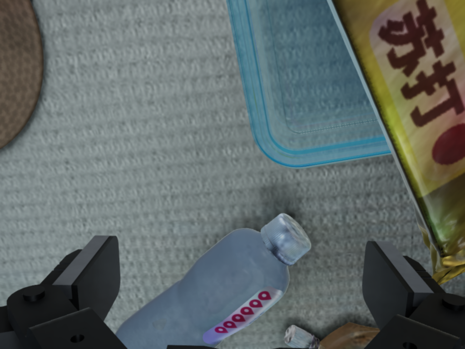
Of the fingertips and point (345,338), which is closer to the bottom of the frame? point (345,338)
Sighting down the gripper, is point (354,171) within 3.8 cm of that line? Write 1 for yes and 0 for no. 0
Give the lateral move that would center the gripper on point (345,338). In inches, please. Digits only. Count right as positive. +3.2
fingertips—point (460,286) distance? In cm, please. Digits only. 23.6
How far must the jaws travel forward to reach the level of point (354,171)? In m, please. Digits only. 0.137
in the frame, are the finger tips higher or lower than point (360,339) higher
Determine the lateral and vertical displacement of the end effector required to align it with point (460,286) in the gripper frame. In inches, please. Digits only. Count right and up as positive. [+6.4, -3.6]
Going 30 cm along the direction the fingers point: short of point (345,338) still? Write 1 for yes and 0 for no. 0
